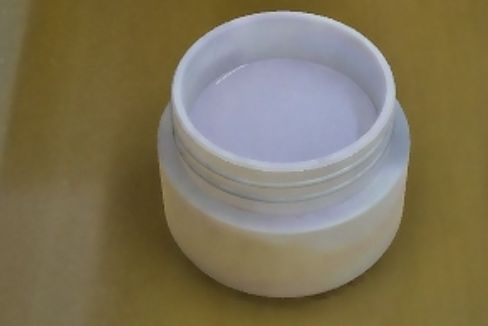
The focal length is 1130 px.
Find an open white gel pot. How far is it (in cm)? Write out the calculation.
Pixel: (290, 147)
Edges: (284, 12), (284, 297)
Span in pixels = 297 - 12 = 285 px
Physical span ≈ 3.8 cm
Distance from the camera = focal length * physical span / span in pixels = 1130 * 3.8 / 285 = 15.1 cm
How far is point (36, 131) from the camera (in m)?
0.175
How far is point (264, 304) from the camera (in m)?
0.151
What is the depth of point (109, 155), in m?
0.171
